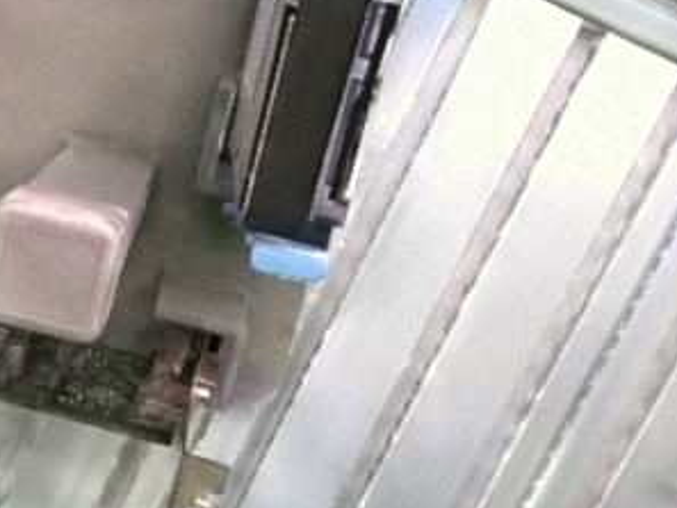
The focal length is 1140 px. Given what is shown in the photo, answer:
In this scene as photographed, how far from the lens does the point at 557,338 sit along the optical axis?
1.422ft

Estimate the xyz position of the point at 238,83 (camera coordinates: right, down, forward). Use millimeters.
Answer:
(-34, -58, 380)

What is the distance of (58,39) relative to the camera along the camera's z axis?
0.371 m

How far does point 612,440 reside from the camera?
1.459 ft

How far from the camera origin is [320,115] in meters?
0.236

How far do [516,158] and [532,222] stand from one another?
0.080 ft

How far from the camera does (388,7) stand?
0.752ft

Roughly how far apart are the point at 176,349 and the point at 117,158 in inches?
2.59

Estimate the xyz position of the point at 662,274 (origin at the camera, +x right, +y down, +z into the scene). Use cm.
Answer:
(11.5, 0.7, 41.9)

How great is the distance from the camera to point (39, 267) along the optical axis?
0.246 m

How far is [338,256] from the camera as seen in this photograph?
16.47 inches

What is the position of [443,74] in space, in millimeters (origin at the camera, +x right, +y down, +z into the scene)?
(37, -64, 407)

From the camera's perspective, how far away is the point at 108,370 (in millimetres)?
350

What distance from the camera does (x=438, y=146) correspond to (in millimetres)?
400
